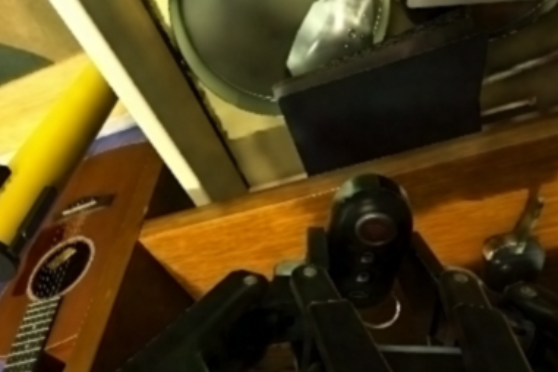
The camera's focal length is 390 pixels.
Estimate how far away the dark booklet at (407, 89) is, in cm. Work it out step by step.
True size: about 12.3 cm
Endpoints: (291, 135), (485, 59)
Apparent size = sqrt((485 - 291)^2 + (135 - 59)^2) = 208 px
Distance = focal length * true size / apparent size = 390 * 12.3 / 208 = 23.1 cm
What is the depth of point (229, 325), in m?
0.102
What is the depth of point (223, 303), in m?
0.106
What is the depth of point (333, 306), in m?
0.098
